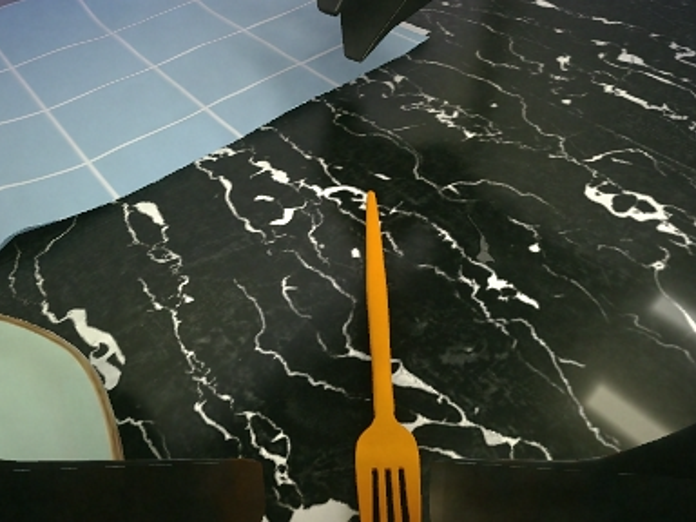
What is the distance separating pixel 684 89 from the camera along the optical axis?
302 millimetres

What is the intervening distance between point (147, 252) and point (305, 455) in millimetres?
139

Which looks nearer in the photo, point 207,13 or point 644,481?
point 644,481

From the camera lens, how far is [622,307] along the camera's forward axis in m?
0.202

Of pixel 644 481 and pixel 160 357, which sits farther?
pixel 160 357

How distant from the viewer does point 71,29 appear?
1.368 ft

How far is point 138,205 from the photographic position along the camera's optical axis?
0.273 metres

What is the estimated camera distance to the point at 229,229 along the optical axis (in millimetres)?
255

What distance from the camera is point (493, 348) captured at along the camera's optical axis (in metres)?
0.196

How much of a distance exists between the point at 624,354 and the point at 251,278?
6.81 inches

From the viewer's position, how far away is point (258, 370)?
7.87 inches

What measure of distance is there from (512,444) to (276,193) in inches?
7.07

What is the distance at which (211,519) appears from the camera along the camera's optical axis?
63 mm

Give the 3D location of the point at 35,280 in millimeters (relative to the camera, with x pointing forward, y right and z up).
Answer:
(243, -158, -10)

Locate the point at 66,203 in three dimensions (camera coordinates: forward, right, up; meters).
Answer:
(0.269, -0.158, 0.032)

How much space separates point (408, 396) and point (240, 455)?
69 millimetres
